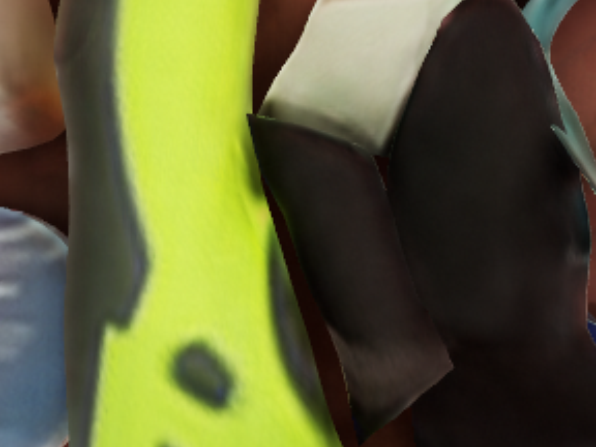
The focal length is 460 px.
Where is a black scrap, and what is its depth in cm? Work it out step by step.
Location: (470, 234)
Endpoints: (308, 288), (585, 203)
Apparent span = √((585 - 308)² + (288 - 203)²) = 290 px
True span ≈ 6.1 cm
Distance from the camera = focal length × true span / apparent span = 460 × 6.1 / 290 = 9.7 cm
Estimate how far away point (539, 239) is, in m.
0.09
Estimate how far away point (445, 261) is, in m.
0.10
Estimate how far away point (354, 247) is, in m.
0.10
